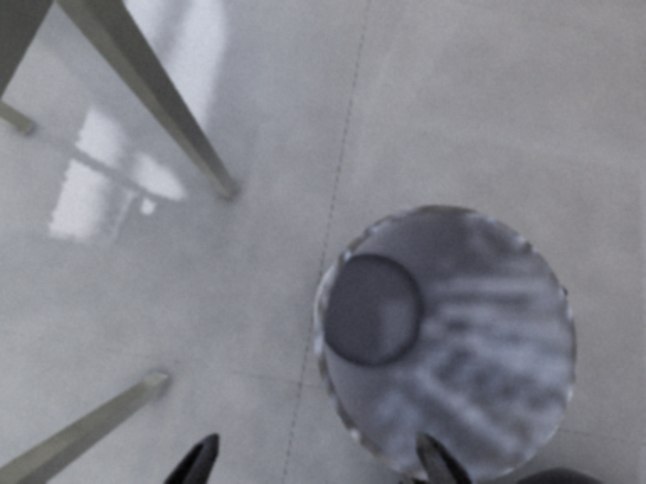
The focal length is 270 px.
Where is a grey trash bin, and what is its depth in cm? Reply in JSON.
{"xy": [476, 313], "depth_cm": 34.3}
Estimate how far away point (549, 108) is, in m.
0.552
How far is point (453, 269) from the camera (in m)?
0.359
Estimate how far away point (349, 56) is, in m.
0.543
